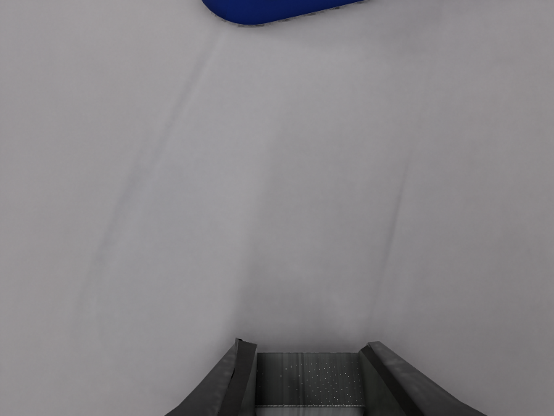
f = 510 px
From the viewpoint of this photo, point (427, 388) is 0.078m away.
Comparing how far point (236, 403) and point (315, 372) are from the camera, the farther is point (315, 372).
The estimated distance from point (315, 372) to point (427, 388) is 0.035m.
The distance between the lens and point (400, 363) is 0.092m.
